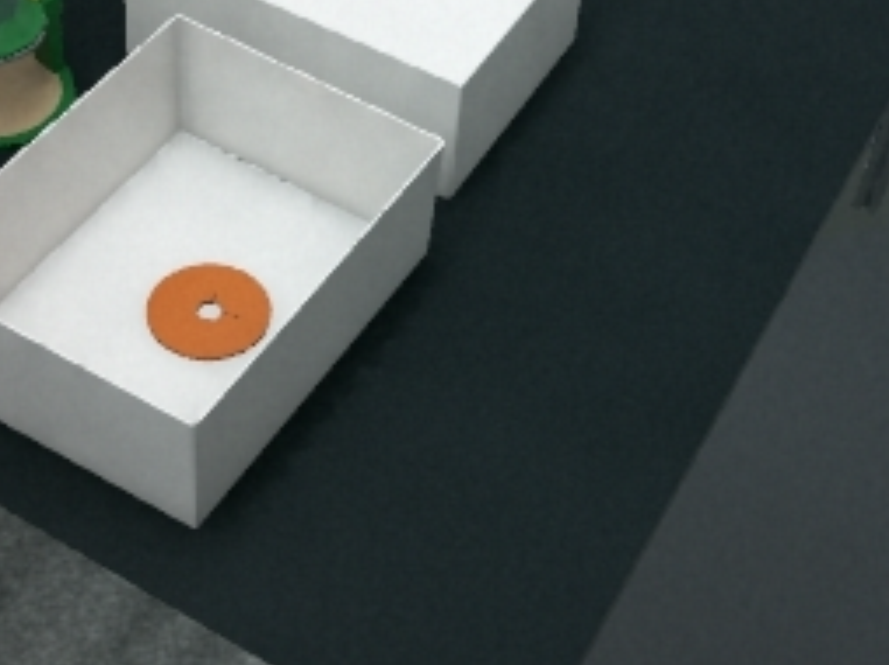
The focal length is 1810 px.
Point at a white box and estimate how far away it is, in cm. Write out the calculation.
Position in the image: (274, 197)
Edges: (18, 429), (312, 77)
Span in the image = sqrt((312 - 18)^2 + (429 - 77)^2) = 459 px
Actual span ≈ 40.8 cm
Distance from the camera = focal length * actual span / span in the image = 1810 * 40.8 / 459 = 160.9 cm
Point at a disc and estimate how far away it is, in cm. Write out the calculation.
Position in the image: (169, 323)
Edges: (147, 311), (273, 311)
Span in the image = 273 - 147 = 126 px
Actual span ≈ 10.9 cm
Distance from the camera = focal length * actual span / span in the image = 1810 * 10.9 / 126 = 156.6 cm
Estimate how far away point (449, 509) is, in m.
1.51
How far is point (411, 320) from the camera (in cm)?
163.8
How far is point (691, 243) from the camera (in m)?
1.75
